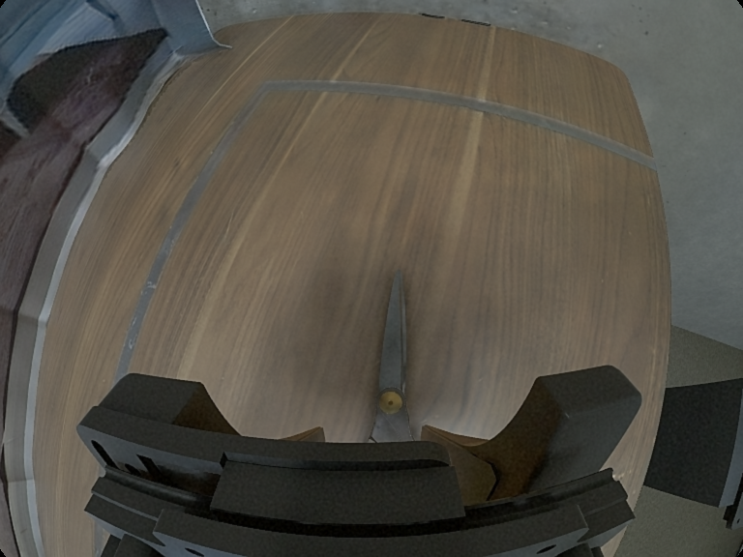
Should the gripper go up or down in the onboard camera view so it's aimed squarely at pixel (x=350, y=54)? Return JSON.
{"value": "up"}
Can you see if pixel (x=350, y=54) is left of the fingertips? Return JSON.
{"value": true}
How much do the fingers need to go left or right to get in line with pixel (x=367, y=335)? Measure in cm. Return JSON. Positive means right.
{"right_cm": -0.3}
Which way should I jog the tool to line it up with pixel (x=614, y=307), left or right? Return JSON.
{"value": "right"}
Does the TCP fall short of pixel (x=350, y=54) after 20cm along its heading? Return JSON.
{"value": true}
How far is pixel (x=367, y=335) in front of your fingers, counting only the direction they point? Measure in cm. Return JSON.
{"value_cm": 8.4}
